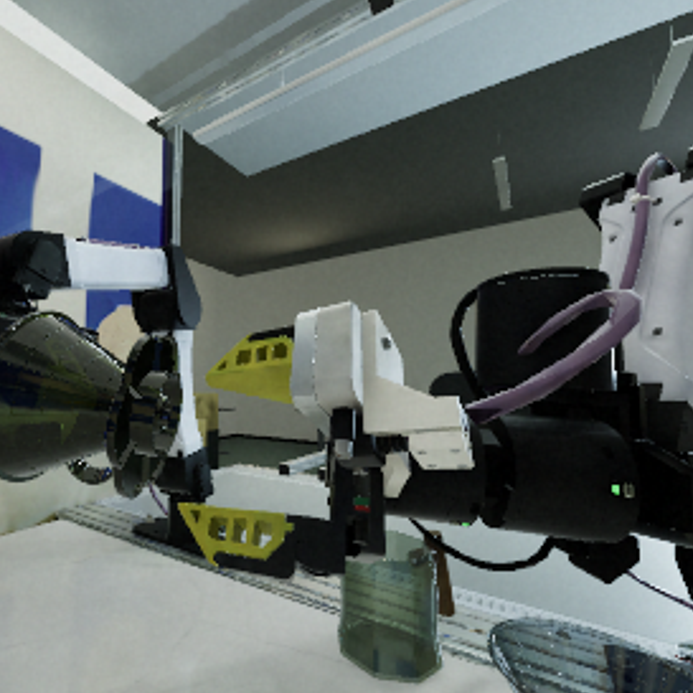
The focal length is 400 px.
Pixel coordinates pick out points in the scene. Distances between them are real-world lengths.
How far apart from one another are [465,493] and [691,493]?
99 mm

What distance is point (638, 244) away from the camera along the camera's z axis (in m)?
0.330

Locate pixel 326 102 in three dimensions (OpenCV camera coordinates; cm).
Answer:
(-11.2, -64.5, 108.3)

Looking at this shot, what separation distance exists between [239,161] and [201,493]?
1.111 metres

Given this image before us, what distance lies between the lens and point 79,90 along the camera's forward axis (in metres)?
0.743

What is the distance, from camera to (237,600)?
0.444 m

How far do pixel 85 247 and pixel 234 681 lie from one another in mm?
451

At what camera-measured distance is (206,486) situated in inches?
22.92

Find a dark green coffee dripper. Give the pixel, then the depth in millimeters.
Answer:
[34, 402], 165 millimeters

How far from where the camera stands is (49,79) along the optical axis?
67.5 cm

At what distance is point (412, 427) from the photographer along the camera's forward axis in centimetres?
13.5

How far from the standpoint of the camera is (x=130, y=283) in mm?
461

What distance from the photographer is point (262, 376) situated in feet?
0.751

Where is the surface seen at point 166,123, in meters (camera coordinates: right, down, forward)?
(-0.533, -0.614, 0.984)
